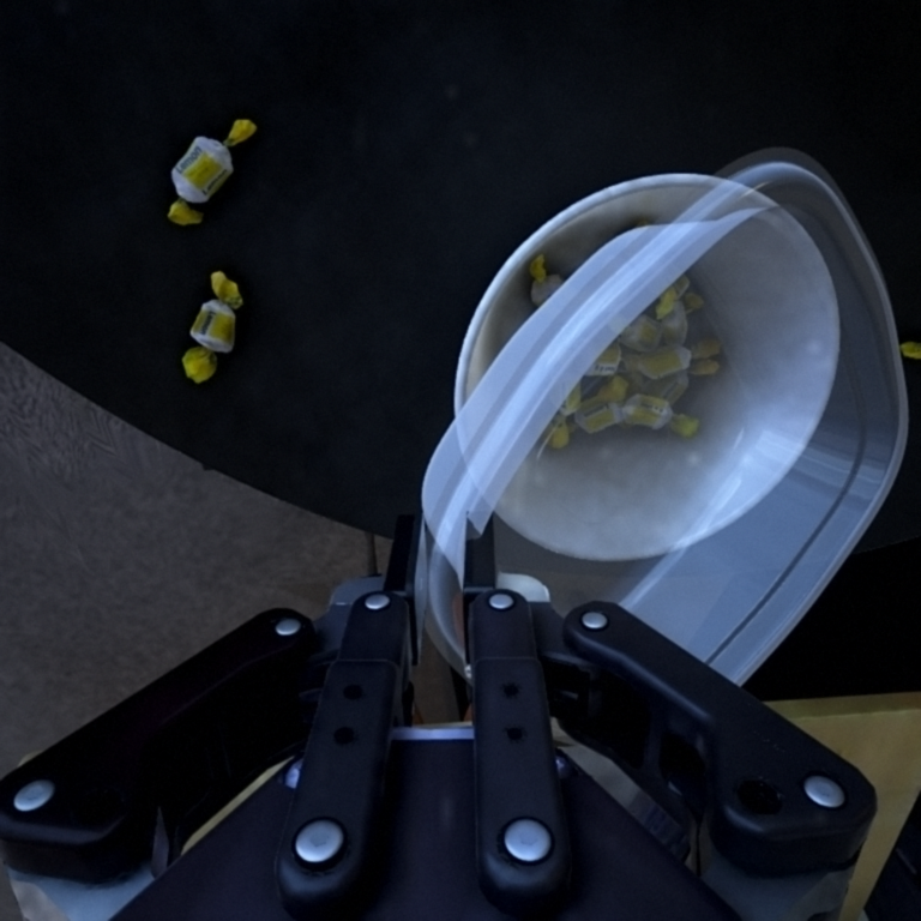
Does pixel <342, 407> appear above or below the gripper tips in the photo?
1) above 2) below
1)
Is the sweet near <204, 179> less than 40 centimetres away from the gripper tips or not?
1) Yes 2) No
1)
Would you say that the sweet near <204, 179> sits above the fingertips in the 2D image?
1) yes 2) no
1)
